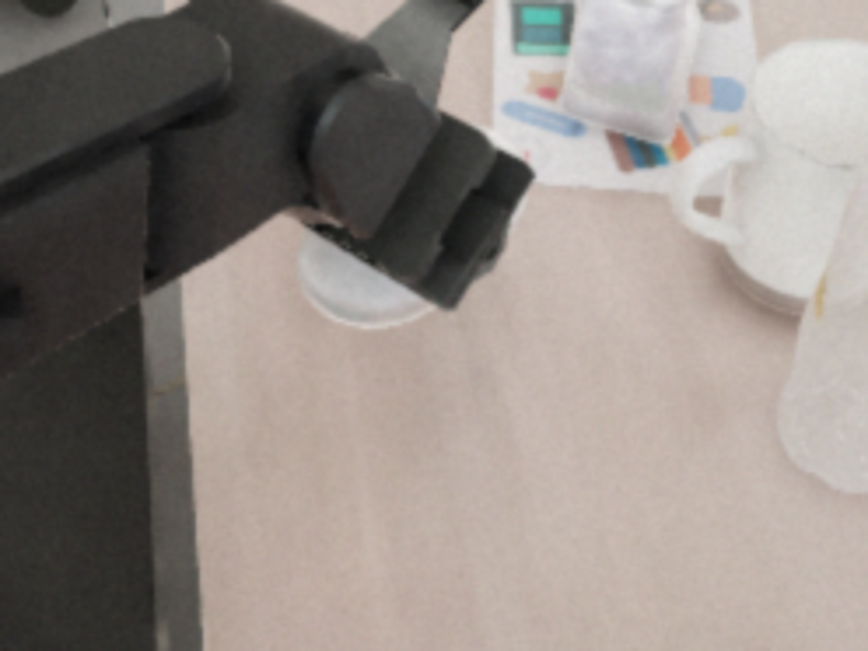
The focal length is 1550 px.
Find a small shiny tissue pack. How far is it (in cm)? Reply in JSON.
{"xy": [638, 85], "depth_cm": 84.0}
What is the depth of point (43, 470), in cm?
128.9
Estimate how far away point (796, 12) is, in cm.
91.5
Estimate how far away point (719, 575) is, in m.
0.65
